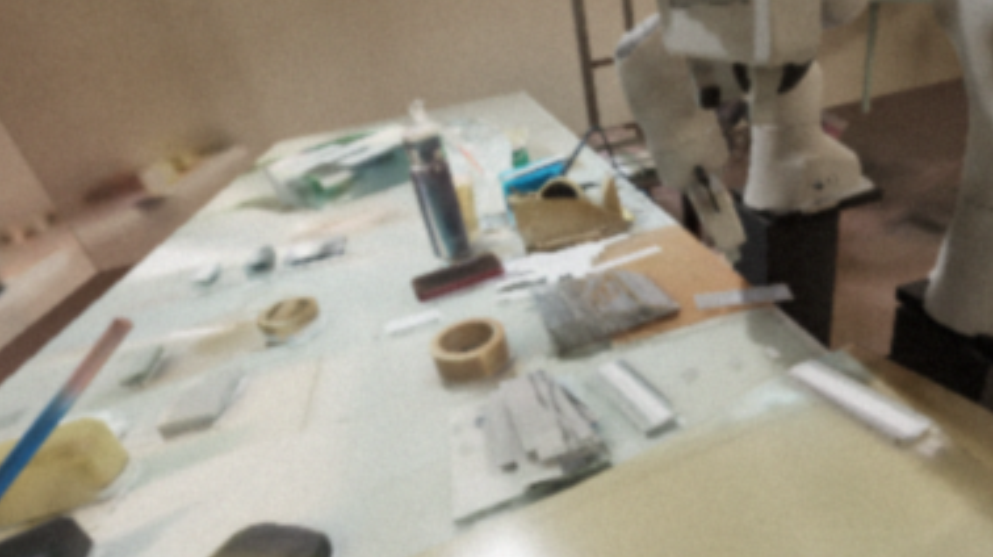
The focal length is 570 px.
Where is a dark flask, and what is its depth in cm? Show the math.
Location: (429, 179)
Edges: (428, 168), (452, 257)
Apparent size = √((452 − 428)² + (257 − 168)²) = 92 px
Physical size ≈ 17.0 cm
Depth = focal length × physical size / apparent size = 570 × 17.0 / 92 = 105.3 cm
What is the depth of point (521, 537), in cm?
49.2
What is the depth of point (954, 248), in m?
0.629
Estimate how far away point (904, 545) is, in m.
0.429
